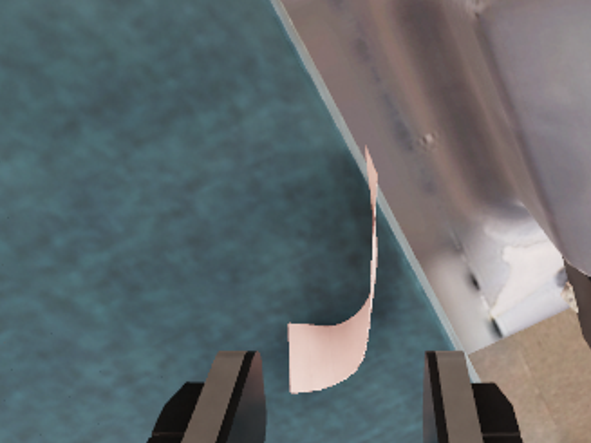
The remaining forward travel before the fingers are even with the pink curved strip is 5 centimeters.
